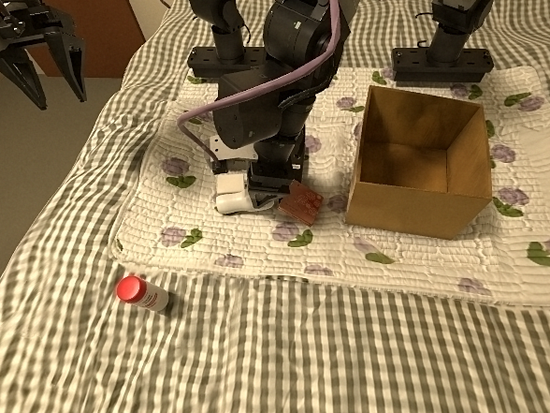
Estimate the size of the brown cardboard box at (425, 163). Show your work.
True size ~ 24.4 cm
Endpoints: (414, 235), (436, 95)
Size in pixels = sqrt((436 - 414)**2 + (235 - 95)**2) = 142 px
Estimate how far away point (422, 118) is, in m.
0.525
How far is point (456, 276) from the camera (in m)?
0.441
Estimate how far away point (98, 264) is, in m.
0.458
